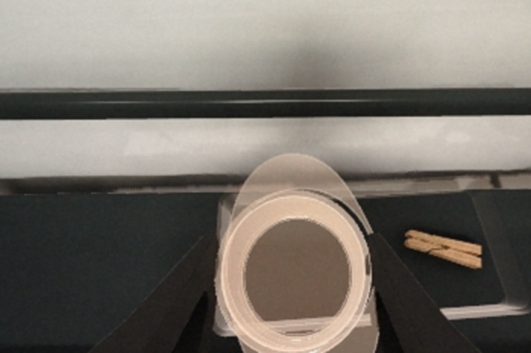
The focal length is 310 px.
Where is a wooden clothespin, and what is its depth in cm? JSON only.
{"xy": [427, 243], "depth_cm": 16.0}
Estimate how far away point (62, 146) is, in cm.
18.3
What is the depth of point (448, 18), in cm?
10.8
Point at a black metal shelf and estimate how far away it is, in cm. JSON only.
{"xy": [18, 293], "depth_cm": 15.7}
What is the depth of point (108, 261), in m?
0.17
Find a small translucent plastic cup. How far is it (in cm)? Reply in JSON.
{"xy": [319, 278], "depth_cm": 8.6}
